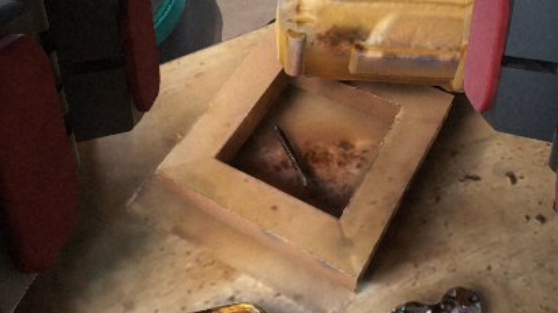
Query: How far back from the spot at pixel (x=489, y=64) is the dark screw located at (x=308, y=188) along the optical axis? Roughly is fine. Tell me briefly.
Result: Just about 0.09 metres.
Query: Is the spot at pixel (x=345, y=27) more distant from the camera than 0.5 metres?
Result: No.
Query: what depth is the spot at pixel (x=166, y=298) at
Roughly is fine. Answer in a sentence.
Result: Its depth is about 0.20 metres.
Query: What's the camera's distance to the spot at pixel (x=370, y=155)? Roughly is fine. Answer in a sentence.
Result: I'd estimate 0.24 metres.
